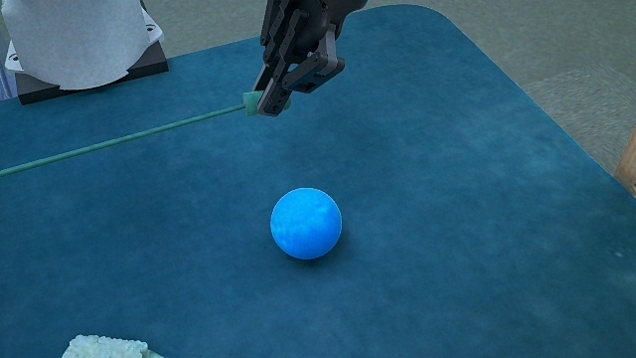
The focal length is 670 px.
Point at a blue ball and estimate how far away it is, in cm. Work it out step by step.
Pixel: (306, 219)
Endpoints: (270, 223), (341, 223)
Size in the image = 341 − 270 = 71 px
Physical size ≈ 6.2 cm
Distance from the camera = focal length × physical size ÷ size in the image = 670 × 6.2 ÷ 71 = 58.5 cm
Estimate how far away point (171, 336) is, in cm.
55.3
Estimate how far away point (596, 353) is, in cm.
53.9
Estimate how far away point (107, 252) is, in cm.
61.5
